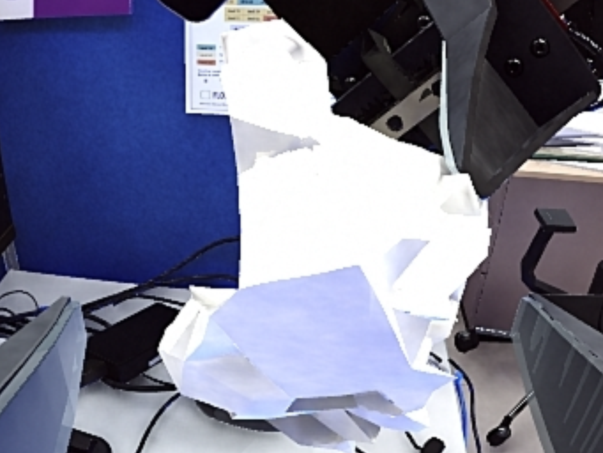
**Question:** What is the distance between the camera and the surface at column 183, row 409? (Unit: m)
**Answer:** 0.511 m

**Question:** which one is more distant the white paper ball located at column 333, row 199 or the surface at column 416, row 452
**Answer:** the surface at column 416, row 452

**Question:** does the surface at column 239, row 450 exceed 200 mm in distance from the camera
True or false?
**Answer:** true

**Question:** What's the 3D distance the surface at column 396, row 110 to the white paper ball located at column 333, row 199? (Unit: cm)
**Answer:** 12.3 cm

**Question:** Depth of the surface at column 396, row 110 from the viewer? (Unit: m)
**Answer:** 0.193 m

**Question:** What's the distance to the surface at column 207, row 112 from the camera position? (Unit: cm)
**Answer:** 63.2 cm

